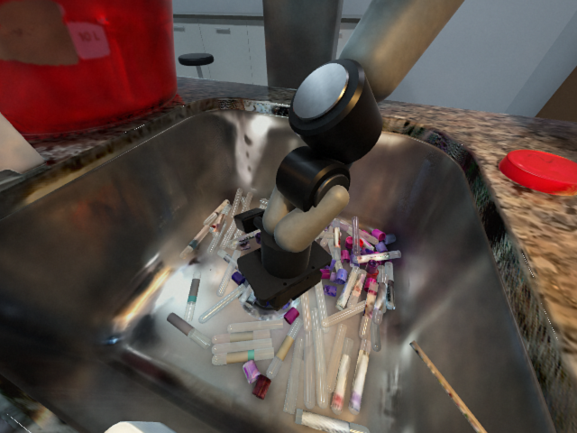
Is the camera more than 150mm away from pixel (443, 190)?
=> Yes.
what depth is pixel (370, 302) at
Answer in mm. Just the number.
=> 296
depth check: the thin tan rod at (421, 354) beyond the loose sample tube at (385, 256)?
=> No.
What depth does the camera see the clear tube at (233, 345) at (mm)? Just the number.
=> 271
